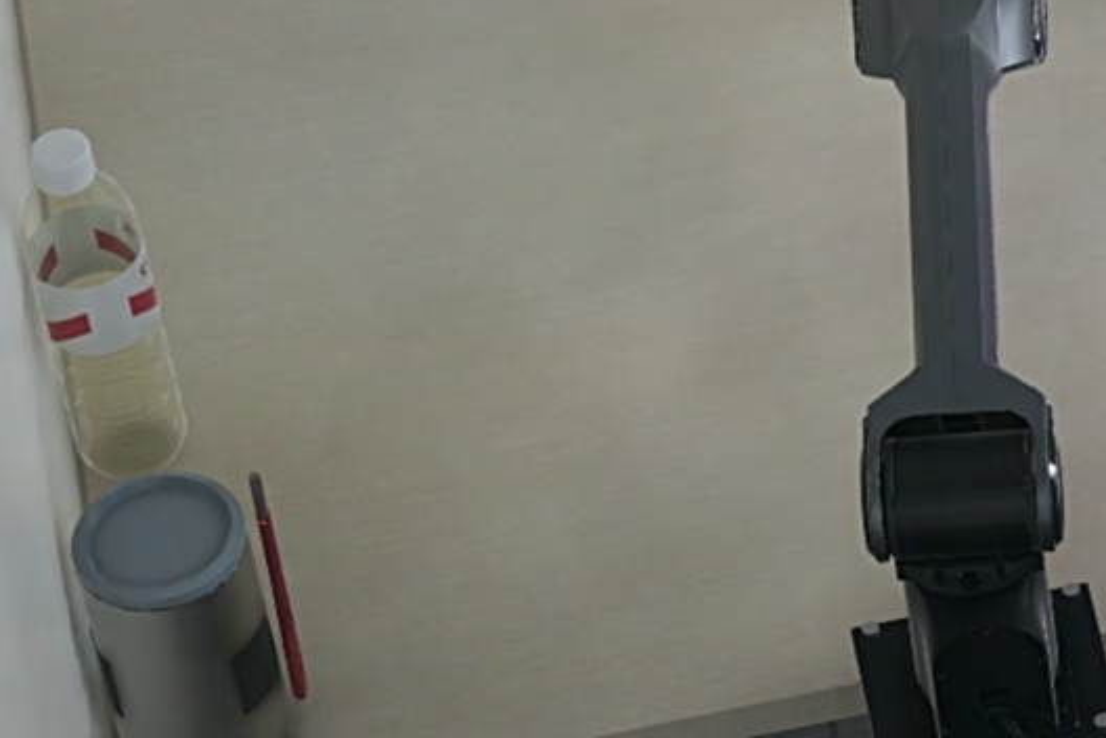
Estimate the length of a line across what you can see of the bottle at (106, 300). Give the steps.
Physical size ~ 6.0 cm
Endpoints: (41, 317), (154, 289)
Size in pixels = sqrt((154 - 41)**2 + (317 - 289)**2) = 116 px
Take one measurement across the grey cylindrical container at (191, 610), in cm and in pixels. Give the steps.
Physical size ~ 8.8 cm
Endpoints: (92, 635), (263, 593)
Size in pixels = sqrt((263 - 92)**2 + (635 - 593)**2) = 176 px
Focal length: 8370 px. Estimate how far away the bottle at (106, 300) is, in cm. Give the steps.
Distance = focal length * physical size / size in pixels = 8370 * 6.0 / 116 = 432.9 cm
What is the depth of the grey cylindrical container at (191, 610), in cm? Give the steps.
Distance = focal length * physical size / size in pixels = 8370 * 8.8 / 176 = 418.5 cm
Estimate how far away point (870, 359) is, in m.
4.43
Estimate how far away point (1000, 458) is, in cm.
410.9
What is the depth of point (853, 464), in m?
4.38
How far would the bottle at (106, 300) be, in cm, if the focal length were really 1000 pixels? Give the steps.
Distance = focal length * physical size / size in pixels = 1000 * 6.0 / 116 = 51.7 cm
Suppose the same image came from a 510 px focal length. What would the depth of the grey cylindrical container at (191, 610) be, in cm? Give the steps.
Distance = focal length * physical size / size in pixels = 510 * 8.8 / 176 = 25.5 cm
